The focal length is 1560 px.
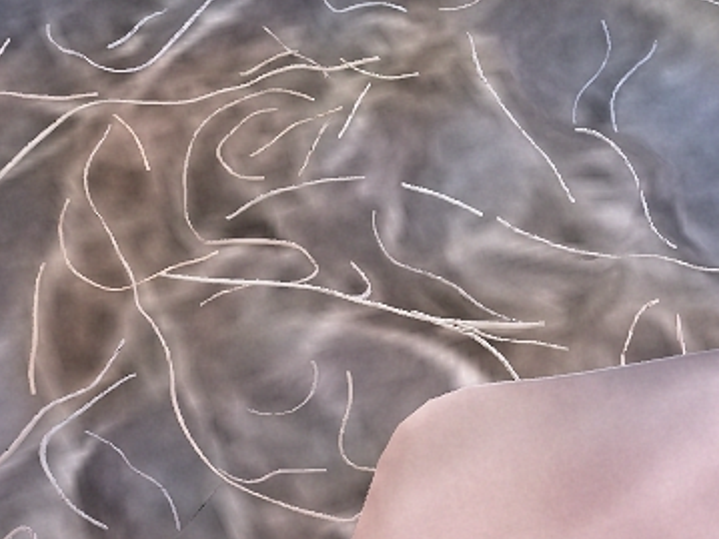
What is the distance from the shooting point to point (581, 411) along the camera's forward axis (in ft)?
0.959

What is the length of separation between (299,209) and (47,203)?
62 millimetres

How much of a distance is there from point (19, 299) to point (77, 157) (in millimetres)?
45

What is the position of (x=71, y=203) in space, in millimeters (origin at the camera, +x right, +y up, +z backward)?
(-71, 16, -395)

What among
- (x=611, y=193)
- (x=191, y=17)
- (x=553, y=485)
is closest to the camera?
(x=553, y=485)

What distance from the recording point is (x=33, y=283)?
0.381 m

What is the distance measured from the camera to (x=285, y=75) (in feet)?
1.391

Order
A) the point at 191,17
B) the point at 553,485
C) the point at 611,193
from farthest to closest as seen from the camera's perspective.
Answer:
the point at 191,17
the point at 611,193
the point at 553,485

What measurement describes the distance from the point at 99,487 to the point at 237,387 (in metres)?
0.039

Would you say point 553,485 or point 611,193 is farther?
point 611,193

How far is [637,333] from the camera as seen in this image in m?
0.370

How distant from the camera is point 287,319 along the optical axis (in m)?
0.370

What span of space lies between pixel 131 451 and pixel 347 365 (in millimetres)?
53

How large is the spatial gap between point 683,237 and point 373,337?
0.087 metres

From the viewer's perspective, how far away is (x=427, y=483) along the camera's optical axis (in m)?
0.285

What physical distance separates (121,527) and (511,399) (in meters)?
0.098

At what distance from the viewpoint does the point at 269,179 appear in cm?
39.9

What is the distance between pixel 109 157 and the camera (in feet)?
1.328

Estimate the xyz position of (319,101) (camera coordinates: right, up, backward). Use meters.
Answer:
(-0.010, 0.044, -0.416)

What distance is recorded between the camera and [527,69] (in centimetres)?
42.6

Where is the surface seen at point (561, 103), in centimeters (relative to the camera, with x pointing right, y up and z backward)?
(5.4, 4.4, -41.9)

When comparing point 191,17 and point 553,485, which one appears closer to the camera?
point 553,485
